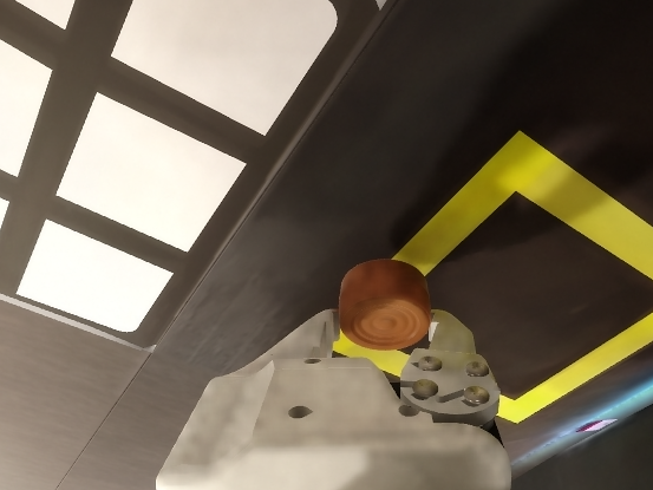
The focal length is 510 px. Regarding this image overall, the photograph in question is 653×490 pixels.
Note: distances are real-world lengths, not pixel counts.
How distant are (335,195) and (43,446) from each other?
26.4 centimetres

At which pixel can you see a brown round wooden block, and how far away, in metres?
[367,306], 0.169 metres

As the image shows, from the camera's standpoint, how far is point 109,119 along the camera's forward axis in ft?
0.569

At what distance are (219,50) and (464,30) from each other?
72 mm

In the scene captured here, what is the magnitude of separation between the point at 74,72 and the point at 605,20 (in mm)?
158

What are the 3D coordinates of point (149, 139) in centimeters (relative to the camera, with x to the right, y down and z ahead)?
(-5.9, -3.5, 17.7)

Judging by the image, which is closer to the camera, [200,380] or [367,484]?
[367,484]

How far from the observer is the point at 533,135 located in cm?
16.3

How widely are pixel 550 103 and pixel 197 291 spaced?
0.158 meters

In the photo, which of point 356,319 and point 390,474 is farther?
point 356,319

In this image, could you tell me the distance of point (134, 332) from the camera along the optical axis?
24.7 centimetres

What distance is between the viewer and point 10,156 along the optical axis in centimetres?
18.7

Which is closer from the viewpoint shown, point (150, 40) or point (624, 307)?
point (150, 40)

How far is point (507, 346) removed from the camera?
0.235 m

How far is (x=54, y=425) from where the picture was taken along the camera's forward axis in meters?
0.309

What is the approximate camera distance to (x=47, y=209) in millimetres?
201

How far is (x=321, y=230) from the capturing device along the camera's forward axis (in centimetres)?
19.7

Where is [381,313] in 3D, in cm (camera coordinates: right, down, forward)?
(1.9, 2.3, 17.2)
